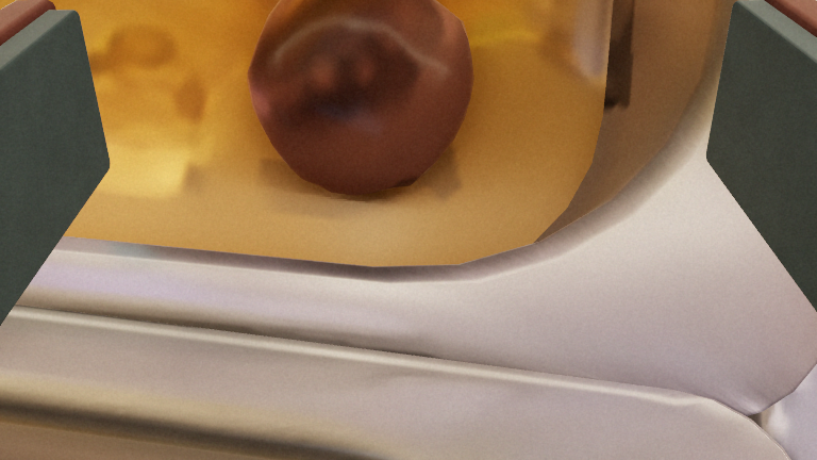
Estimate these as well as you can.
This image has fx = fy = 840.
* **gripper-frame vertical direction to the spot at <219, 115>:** Down.
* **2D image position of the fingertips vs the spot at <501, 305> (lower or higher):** Higher.
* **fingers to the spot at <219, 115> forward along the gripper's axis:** 99 millimeters.
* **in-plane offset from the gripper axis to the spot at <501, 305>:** 16 millimeters right, 47 millimeters down.
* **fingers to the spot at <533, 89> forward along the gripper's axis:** 102 millimeters.
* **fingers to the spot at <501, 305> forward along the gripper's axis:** 13 millimeters.
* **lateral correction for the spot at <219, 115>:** Left.
